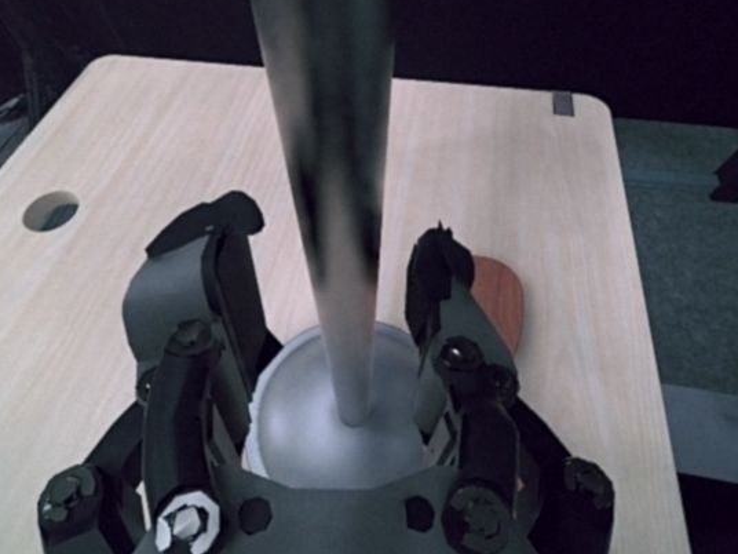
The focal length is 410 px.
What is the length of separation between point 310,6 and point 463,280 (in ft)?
0.238

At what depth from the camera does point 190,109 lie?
454 millimetres

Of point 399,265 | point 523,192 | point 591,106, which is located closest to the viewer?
point 399,265

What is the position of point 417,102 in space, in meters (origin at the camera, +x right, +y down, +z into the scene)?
(0.052, -0.190, 0.461)

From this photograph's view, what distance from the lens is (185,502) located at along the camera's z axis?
58mm

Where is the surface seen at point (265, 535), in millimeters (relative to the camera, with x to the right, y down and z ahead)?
(-16, 40, 61)

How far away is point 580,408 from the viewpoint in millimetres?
286

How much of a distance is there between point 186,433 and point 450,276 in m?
0.076

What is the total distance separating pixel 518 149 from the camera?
422 mm

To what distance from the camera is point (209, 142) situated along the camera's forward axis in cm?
42.5

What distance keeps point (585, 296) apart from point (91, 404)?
377 millimetres

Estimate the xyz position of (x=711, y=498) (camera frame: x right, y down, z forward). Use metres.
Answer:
(0.456, 0.297, 0.575)

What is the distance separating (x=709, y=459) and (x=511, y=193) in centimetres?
49.3

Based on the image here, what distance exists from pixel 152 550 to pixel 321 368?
0.223 metres

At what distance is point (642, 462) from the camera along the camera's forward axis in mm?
269

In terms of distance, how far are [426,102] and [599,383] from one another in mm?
327

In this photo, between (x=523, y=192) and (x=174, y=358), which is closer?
(x=174, y=358)

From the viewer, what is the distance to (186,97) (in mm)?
466

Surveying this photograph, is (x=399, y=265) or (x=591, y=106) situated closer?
(x=399, y=265)

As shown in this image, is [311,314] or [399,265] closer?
[311,314]

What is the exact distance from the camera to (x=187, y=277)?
0.269ft

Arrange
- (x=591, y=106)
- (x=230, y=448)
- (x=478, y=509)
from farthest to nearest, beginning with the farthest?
1. (x=591, y=106)
2. (x=230, y=448)
3. (x=478, y=509)

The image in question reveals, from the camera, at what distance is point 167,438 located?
0.062 m
